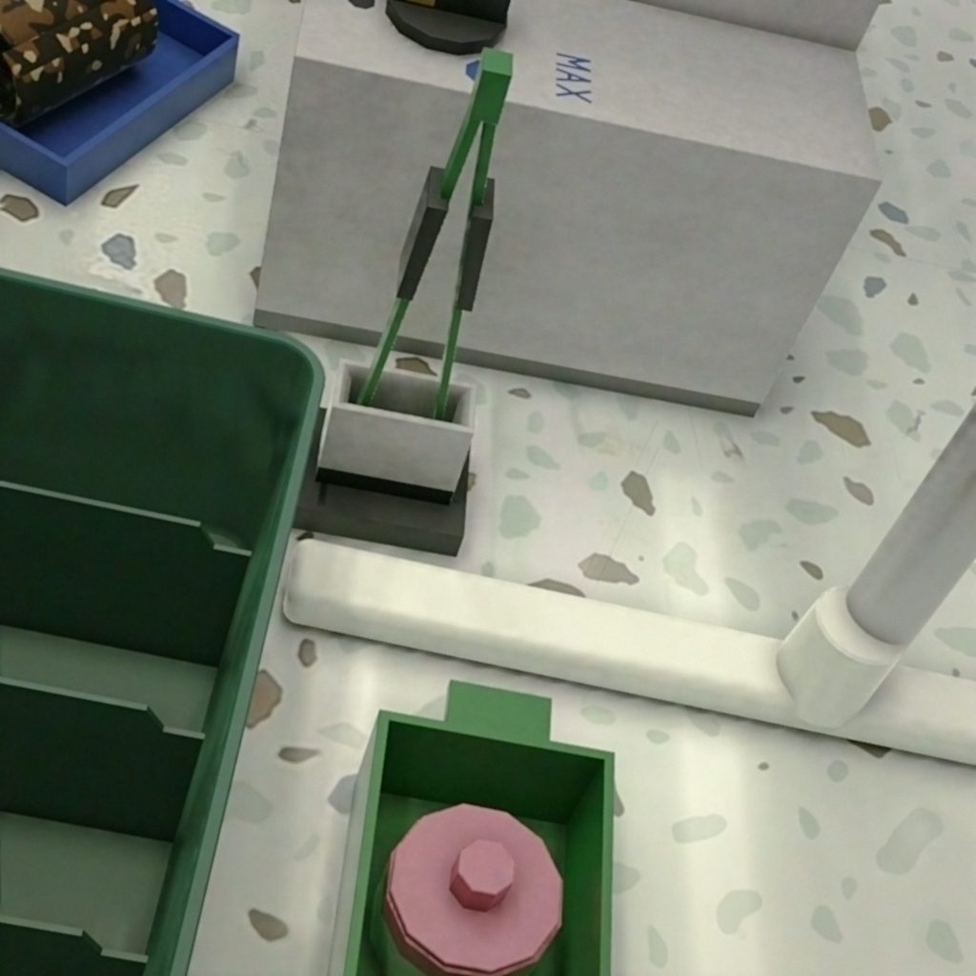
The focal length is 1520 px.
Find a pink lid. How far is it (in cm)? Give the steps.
Location: (459, 892)
Edges: (407, 834), (543, 943)
Size in pixels = sqrt((543 - 407)^2 + (943 - 834)^2) = 174 px
Real size: about 4.6 cm
Depth = focal length * real size / size in pixels = 1520 * 4.6 / 174 = 40.2 cm
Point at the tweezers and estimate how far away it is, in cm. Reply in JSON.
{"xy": [431, 213], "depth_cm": 41.9}
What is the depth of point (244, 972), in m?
0.41
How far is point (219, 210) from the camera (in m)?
0.60
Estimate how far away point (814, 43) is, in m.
0.55
